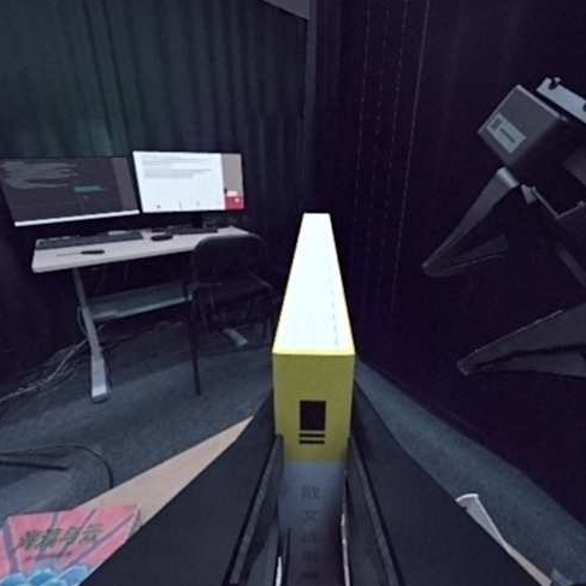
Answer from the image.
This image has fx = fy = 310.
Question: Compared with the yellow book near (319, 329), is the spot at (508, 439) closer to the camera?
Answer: no

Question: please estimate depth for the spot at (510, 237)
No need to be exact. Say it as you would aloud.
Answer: twenty centimetres

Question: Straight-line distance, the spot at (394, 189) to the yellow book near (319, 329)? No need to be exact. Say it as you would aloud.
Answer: one hundred fifty-four centimetres

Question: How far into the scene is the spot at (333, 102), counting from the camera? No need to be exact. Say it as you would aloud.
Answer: one hundred forty-three centimetres

